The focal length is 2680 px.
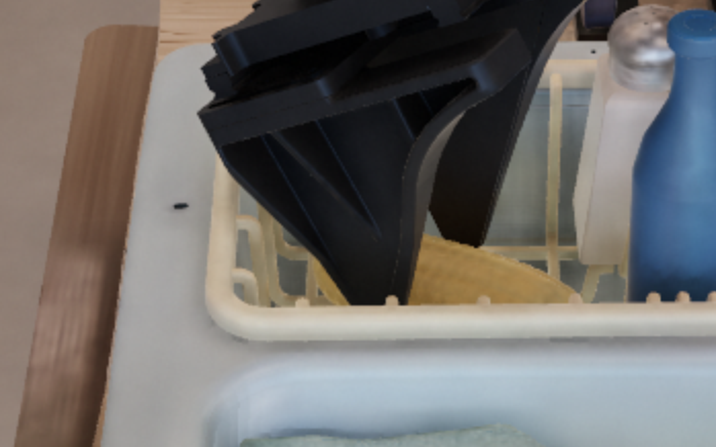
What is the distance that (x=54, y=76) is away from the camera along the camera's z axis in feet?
7.51

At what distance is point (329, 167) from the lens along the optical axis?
740 mm

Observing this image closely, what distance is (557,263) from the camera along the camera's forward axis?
83.1 cm

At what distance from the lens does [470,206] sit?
0.80m

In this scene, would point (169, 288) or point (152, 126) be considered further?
point (152, 126)

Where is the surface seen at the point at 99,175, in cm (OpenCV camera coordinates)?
(-9.3, -1.7, 96.2)

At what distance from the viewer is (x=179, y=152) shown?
804 mm

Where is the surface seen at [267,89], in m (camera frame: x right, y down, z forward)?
(-0.024, -0.036, 0.728)

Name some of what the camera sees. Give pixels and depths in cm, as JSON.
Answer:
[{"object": "blue bottle", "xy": [696, 128], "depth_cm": 72.2}]

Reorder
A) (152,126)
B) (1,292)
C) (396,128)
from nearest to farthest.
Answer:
1. (396,128)
2. (152,126)
3. (1,292)

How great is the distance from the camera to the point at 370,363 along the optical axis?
723mm

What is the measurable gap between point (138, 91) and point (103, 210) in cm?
7.7

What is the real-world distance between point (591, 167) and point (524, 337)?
0.09m

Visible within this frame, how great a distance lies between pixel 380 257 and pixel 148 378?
80mm

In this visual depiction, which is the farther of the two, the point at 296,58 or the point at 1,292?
the point at 1,292

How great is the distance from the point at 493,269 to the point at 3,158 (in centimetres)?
145.7

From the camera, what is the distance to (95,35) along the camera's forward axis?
1.04 m

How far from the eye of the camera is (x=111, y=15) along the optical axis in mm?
2370
